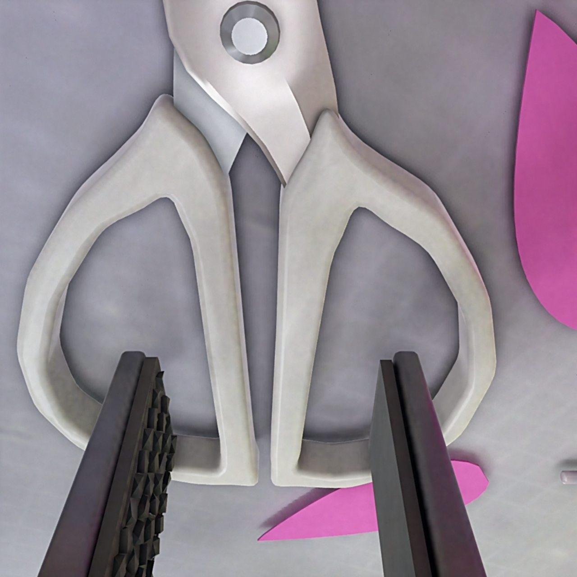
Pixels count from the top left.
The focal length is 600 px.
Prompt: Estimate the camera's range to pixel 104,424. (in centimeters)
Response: 8.8 cm

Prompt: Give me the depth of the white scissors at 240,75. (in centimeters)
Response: 7.8 cm

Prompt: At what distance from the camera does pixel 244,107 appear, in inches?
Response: 3.2 in

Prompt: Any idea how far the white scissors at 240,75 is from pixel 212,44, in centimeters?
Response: 0.5 cm

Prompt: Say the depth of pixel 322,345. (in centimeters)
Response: 12.2 cm

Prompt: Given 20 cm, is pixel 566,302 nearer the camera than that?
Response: yes

